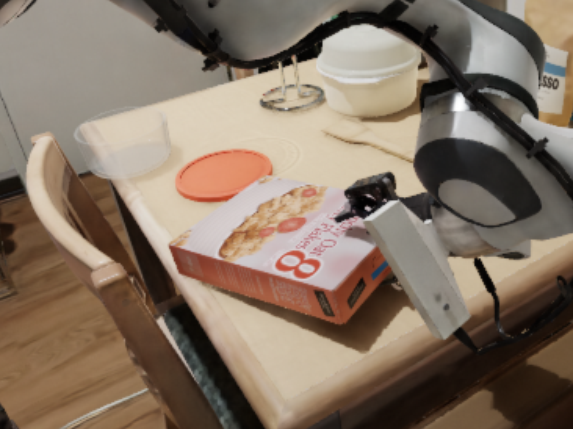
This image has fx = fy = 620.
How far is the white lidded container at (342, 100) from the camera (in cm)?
119.9
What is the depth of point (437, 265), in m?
0.580
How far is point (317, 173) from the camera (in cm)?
101.8
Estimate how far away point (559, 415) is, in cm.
71.8
